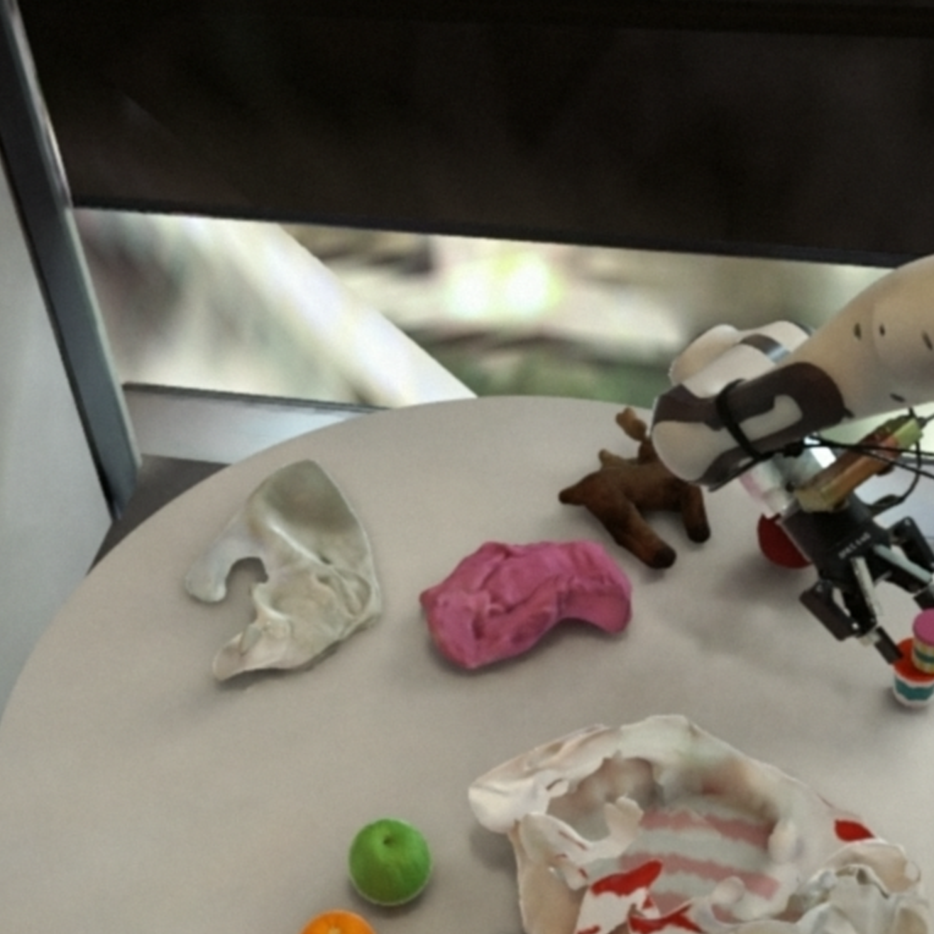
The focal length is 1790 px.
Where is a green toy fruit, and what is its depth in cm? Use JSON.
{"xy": [398, 875], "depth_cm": 160.2}
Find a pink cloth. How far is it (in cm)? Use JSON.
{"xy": [496, 611], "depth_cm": 182.3}
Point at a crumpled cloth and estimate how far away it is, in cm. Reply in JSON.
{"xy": [320, 577], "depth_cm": 188.9}
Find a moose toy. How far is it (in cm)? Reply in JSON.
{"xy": [648, 488], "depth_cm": 191.7}
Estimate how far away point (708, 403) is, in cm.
153.9
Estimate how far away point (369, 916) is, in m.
1.643
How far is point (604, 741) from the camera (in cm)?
156.3
